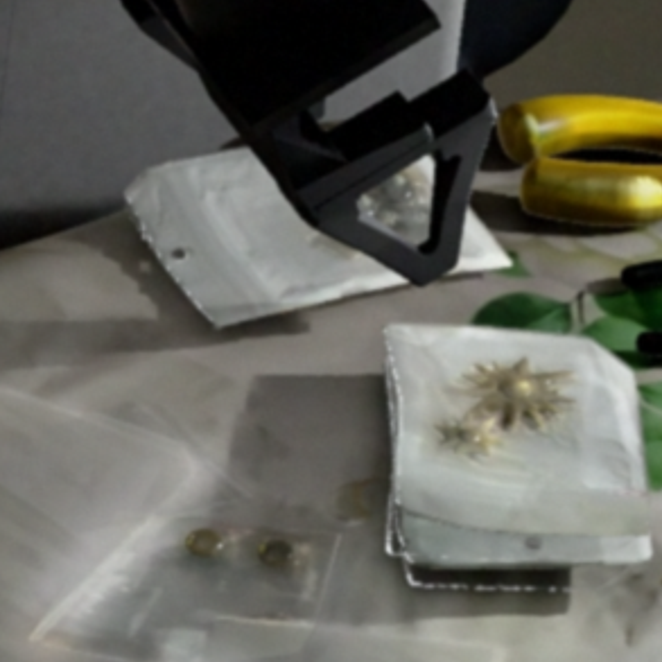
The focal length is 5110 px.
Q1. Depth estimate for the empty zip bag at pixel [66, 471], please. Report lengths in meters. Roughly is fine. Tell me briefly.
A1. Looks like 1.5 metres.

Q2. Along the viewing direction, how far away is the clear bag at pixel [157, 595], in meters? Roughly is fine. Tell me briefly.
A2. 1.5 metres or so.

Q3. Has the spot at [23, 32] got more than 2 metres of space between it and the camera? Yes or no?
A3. No.

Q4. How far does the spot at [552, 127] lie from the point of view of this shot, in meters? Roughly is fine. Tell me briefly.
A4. 1.7 metres from the camera.

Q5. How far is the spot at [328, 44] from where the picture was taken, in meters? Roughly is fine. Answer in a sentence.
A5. It's 1.5 metres away.

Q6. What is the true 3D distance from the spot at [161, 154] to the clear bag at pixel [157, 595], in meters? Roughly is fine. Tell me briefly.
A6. Just about 0.3 metres.

